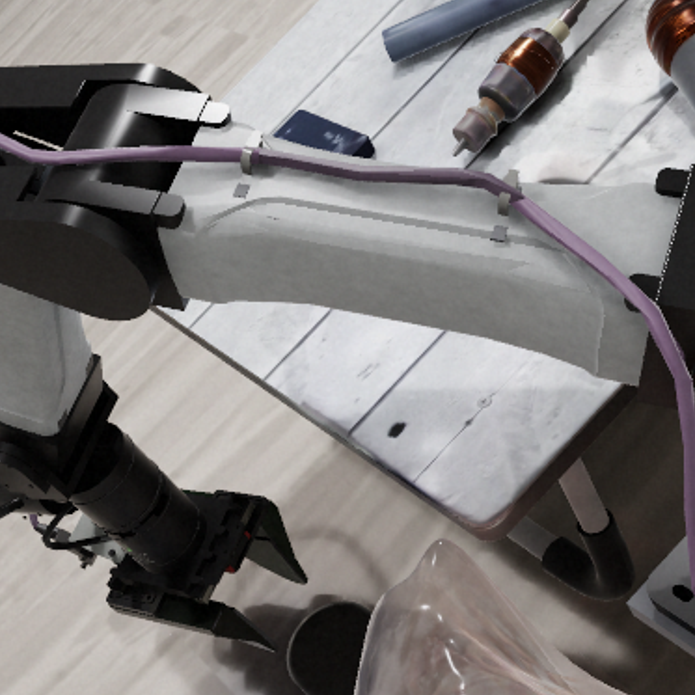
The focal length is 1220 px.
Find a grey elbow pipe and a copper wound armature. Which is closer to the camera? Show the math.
Grey elbow pipe: at (684, 21), depth ≈ 67.8 cm
Copper wound armature: at (509, 99), depth ≈ 74.9 cm
Compare the depths: 67.8 < 74.9
Closer to the camera: grey elbow pipe
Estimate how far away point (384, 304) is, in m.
0.490
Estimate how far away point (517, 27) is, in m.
0.823
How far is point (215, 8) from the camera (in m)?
1.679
